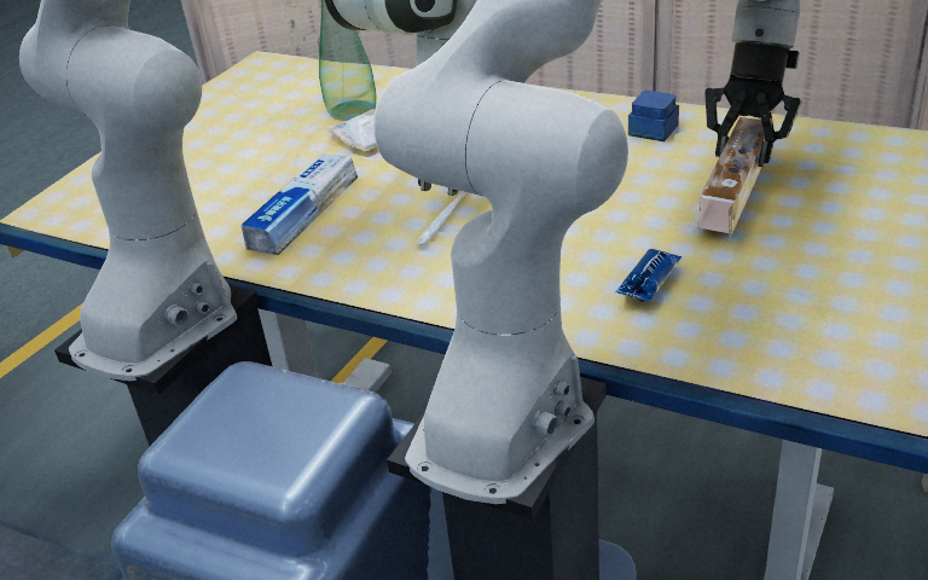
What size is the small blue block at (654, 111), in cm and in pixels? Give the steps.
Actual size: about 8.1 cm
Opposite edges: (650, 140), (657, 91)
Size in the image = sqrt((657 - 650)^2 + (140 - 91)^2) = 49 px
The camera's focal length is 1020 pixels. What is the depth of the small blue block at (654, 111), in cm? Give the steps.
Depth = focal length * actual size / size in the image = 1020 * 8.1 / 49 = 168.6 cm
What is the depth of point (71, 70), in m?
1.127
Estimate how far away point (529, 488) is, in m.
1.040
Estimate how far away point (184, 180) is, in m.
1.249
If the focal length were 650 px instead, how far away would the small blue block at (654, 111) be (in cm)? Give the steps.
Depth = focal length * actual size / size in the image = 650 * 8.1 / 49 = 107.4 cm
